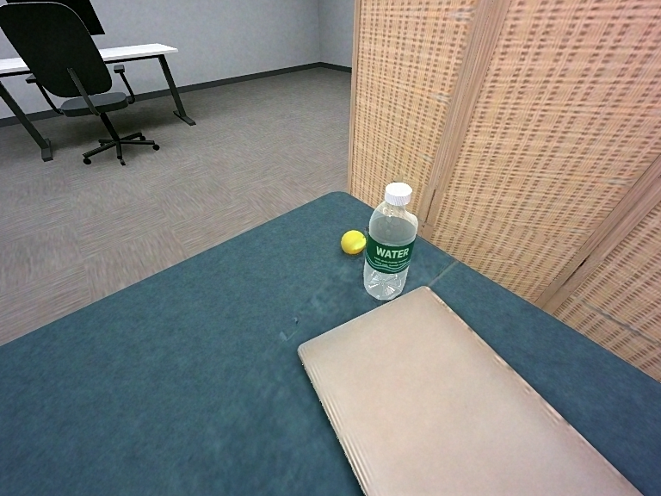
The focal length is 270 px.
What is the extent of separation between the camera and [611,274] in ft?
2.655

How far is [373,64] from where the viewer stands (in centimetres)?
88.0

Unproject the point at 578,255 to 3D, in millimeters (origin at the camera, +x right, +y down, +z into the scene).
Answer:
(786, 23, 854)

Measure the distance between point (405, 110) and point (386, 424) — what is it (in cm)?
83.4

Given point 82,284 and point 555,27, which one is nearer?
point 555,27

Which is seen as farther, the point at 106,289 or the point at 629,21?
the point at 106,289

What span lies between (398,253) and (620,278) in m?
0.887

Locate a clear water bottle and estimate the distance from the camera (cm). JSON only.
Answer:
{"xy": [393, 259], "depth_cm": 35.5}

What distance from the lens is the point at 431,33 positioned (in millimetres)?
668

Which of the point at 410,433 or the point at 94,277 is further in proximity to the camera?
the point at 94,277

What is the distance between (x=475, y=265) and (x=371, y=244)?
798 millimetres

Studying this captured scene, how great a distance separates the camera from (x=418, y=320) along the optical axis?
371 mm

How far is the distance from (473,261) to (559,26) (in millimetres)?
666

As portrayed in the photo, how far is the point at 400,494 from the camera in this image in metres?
0.243

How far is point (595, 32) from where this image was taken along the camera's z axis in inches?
20.76

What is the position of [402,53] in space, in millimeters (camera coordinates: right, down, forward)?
(204, -551, 766)

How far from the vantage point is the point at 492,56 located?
58.9 cm

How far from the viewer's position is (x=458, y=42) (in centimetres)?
61.9
